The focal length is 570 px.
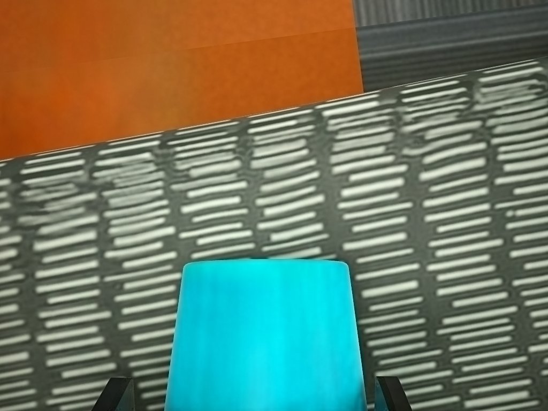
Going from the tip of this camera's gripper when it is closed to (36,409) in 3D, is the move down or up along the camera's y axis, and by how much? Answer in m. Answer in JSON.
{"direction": "down", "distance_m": 0.022}

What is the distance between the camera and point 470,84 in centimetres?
24.7

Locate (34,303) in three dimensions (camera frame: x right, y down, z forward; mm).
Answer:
(-105, 43, 247)

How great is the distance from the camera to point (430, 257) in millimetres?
244

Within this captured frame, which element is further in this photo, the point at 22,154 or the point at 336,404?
the point at 22,154

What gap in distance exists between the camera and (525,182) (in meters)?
0.243

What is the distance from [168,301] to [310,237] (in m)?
0.067

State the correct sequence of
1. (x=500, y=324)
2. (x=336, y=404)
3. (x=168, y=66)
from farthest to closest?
(x=168, y=66) → (x=500, y=324) → (x=336, y=404)

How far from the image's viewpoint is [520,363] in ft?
0.796

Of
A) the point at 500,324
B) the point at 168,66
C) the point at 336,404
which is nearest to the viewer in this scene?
the point at 336,404

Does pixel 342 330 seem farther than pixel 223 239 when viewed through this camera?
No

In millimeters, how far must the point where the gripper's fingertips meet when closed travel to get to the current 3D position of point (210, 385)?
37

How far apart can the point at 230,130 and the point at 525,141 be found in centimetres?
12.7

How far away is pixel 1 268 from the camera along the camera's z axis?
24.8cm

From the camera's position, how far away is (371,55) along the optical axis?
83.8cm

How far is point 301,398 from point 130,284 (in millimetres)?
104

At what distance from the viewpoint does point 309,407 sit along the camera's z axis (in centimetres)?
17.6

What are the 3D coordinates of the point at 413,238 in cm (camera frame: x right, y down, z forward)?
(6.0, 1.4, 24.4)

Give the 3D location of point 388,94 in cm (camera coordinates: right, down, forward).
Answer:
(5.1, -4.9, 25.1)

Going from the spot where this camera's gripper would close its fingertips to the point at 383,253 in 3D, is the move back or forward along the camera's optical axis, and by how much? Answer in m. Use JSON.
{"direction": "forward", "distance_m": 0.031}

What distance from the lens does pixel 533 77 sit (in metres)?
0.245

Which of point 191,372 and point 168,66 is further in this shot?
point 168,66

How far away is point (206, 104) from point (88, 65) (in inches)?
7.27

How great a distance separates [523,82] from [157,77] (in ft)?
2.208

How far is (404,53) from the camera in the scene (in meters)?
0.838

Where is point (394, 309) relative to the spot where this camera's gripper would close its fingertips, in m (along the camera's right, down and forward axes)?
(0.059, -0.023, 0.031)

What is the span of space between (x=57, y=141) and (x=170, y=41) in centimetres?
22.4
